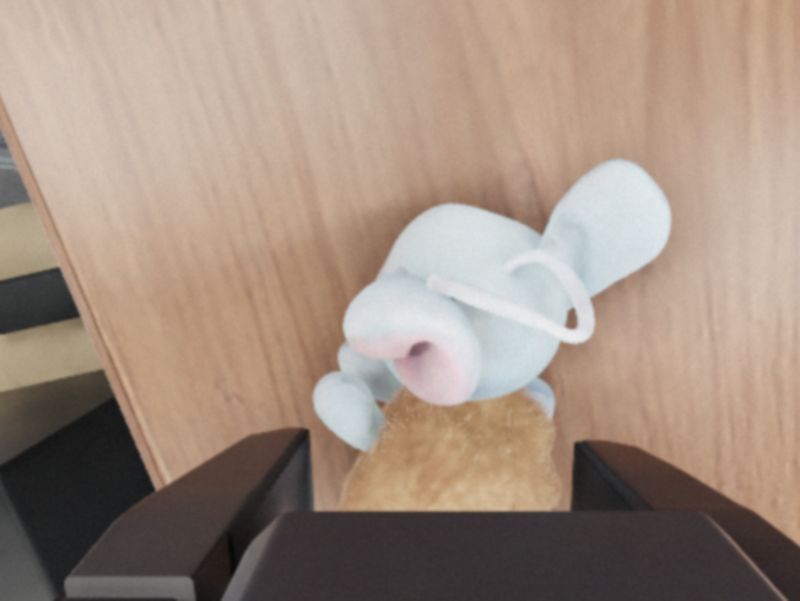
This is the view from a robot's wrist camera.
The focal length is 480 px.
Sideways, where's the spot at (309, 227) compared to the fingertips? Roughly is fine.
Approximately 3 centimetres left.
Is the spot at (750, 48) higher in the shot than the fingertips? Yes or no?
Yes.
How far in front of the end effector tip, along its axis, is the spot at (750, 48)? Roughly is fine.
2 centimetres forward.
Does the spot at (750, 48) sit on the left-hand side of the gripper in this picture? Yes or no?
no
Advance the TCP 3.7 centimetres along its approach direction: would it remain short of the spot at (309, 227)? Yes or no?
no
